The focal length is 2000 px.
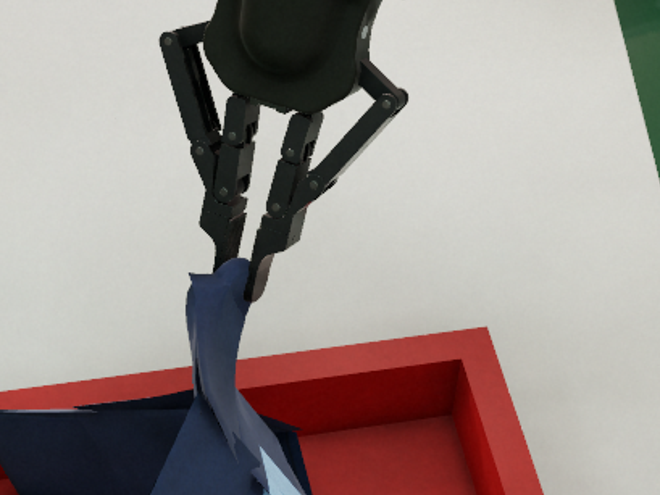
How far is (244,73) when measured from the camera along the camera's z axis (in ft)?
2.998

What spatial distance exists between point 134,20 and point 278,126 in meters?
0.146

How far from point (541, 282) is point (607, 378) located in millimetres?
86

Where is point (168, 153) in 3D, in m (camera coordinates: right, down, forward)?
(-0.109, -0.063, 1.369)

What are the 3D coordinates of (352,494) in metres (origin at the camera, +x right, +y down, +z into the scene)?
(0.013, 0.147, 1.186)

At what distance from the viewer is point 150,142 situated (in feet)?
4.512

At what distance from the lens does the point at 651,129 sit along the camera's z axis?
8.088 feet

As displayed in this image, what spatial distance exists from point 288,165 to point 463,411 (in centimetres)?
32.5

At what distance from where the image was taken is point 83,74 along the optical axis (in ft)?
4.643

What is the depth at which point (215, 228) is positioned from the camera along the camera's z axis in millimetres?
938

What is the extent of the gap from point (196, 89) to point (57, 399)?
0.285 metres

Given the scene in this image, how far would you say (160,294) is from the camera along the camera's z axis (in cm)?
128.6

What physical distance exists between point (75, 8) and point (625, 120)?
404mm

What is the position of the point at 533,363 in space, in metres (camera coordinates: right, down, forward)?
(0.129, 0.074, 1.265)

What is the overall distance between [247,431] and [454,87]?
0.512 meters

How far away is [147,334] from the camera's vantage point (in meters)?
1.264

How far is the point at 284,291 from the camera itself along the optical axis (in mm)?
1294

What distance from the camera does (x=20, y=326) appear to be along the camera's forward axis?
4.142ft
